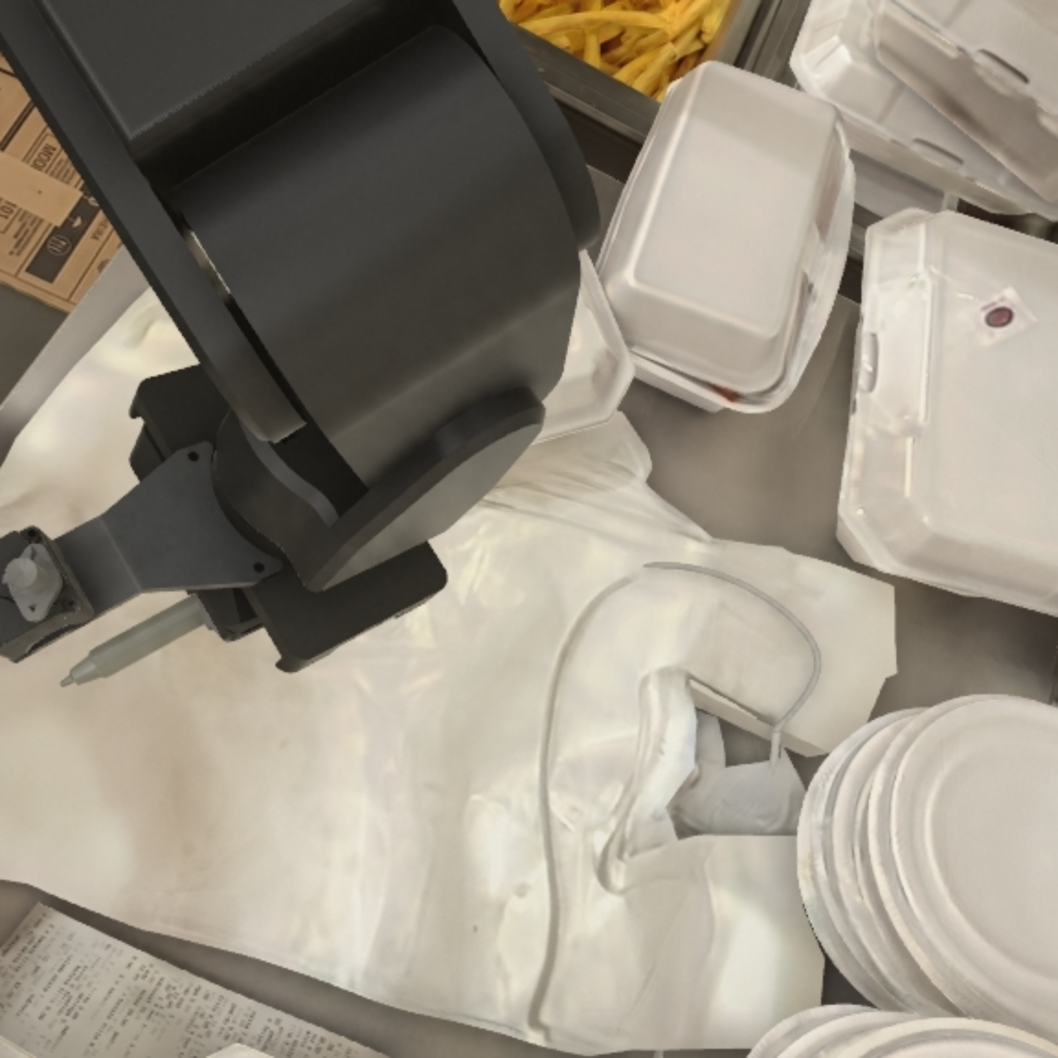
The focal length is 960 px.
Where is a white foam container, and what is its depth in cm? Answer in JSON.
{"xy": [744, 169], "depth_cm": 53.0}
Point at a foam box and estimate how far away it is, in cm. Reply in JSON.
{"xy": [983, 489], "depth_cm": 47.2}
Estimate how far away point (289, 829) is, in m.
0.421
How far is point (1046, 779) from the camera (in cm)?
40.2
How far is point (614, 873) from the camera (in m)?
0.422
